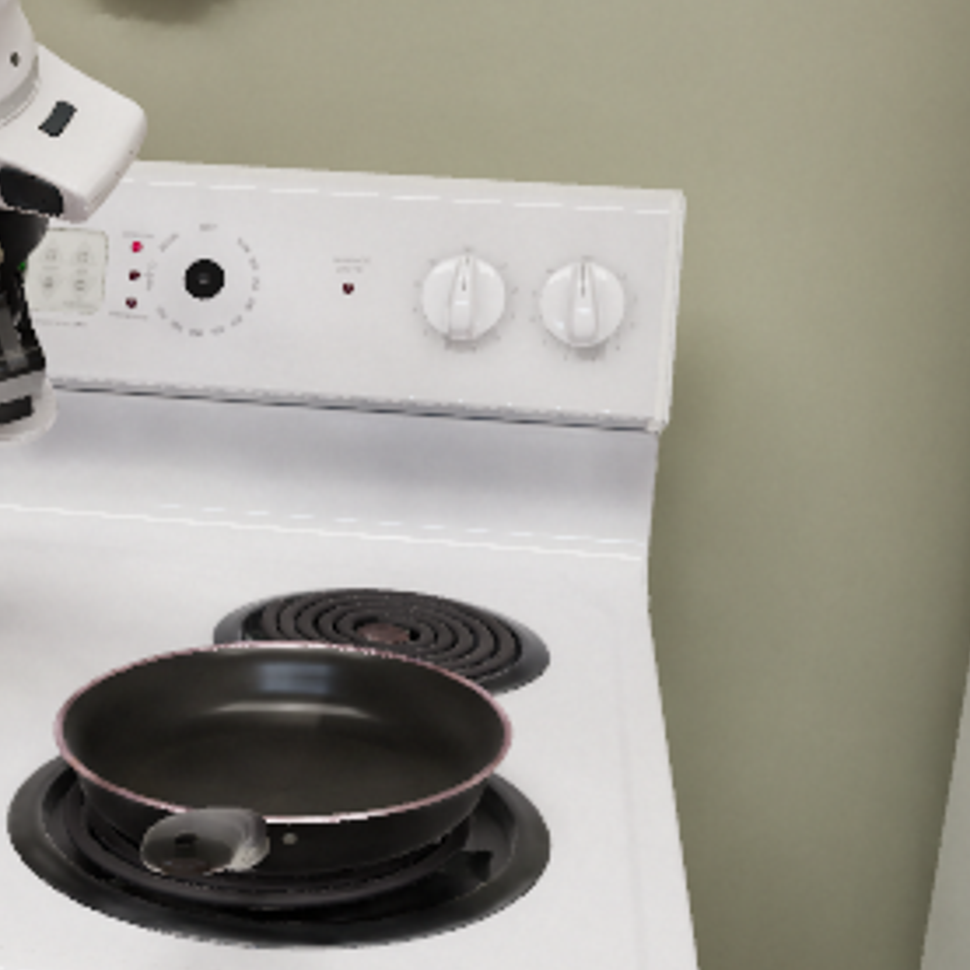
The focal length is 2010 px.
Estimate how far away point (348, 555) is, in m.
1.302
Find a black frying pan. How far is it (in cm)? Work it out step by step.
Pixel: (313, 754)
Edge pixels: (67, 762), (507, 750)
Span in pixels = √((507 - 67)² + (762 - 750)²) = 440 px
True span ≈ 19.7 cm
Depth = focal length × true span / span in pixels = 2010 × 19.7 / 440 = 90.0 cm
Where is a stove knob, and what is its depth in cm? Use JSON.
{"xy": [474, 302], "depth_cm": 120.9}
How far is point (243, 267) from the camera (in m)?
1.247
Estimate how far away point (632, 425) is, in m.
1.255
